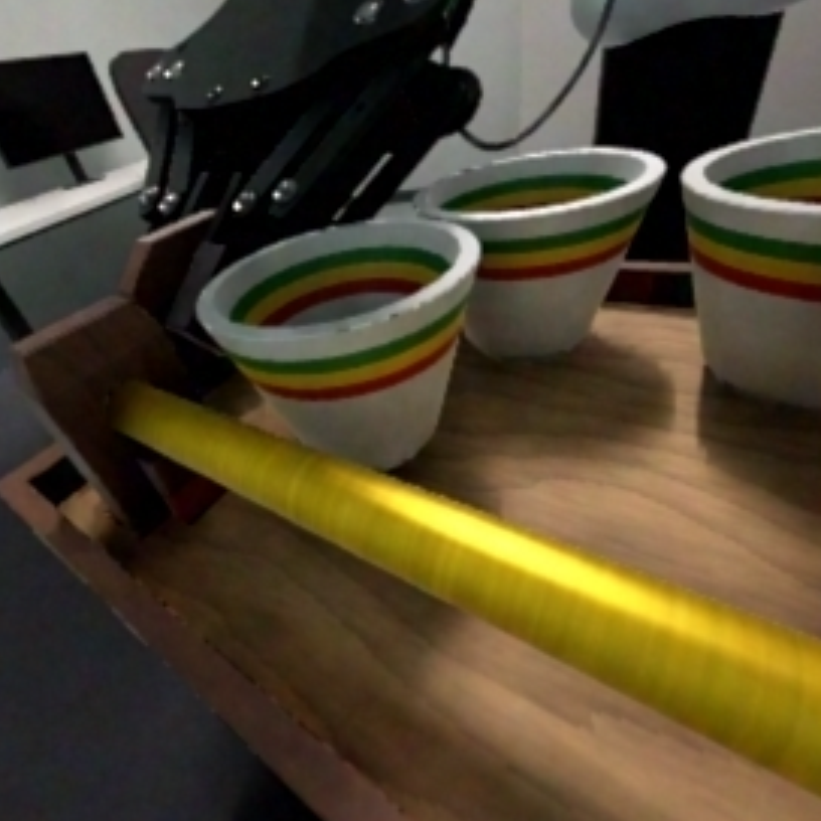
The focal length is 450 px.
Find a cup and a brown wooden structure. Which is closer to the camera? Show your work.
Cup: at (318, 312), depth ≈ 8.1 cm
Brown wooden structure: at (73, 372), depth ≈ 6.1 cm
Comparison: 6.1 < 8.1
Closer to the camera: brown wooden structure
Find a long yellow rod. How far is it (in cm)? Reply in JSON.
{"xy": [807, 728], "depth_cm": 2.3}
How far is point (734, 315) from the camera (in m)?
0.06
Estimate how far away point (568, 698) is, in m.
0.04
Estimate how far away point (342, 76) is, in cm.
8.9
